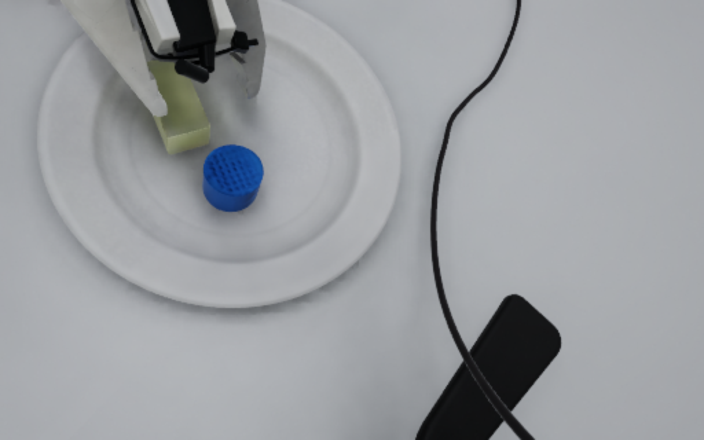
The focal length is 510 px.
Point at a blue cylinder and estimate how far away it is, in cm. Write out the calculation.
Position in the image: (239, 164)
Opposite edges: (230, 211), (235, 144)
Apparent size = √((235 - 230)² + (211 - 144)²) = 67 px
Actual size ≈ 3.1 cm
Depth = focal length × actual size / apparent size = 510 × 3.1 / 67 = 23.6 cm
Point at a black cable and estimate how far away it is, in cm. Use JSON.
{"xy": [479, 380], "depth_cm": 16.4}
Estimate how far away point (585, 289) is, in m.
0.29
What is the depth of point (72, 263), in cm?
22.0
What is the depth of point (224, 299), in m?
0.22
